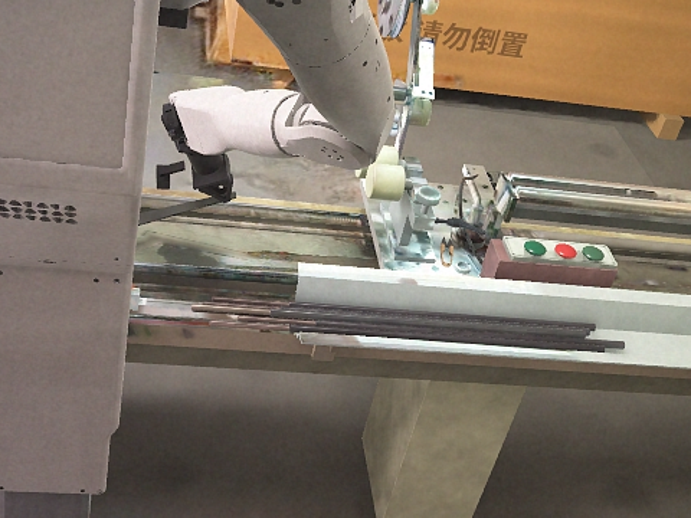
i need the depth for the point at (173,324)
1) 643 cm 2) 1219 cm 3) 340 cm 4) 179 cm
4
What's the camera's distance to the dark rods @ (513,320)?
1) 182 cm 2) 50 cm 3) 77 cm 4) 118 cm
1
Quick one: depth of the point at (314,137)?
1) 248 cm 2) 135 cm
2
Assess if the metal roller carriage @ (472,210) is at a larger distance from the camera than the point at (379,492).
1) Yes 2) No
2
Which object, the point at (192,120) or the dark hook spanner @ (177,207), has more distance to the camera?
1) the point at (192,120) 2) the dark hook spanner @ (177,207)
2
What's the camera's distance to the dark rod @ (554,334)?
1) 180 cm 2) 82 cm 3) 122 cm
1
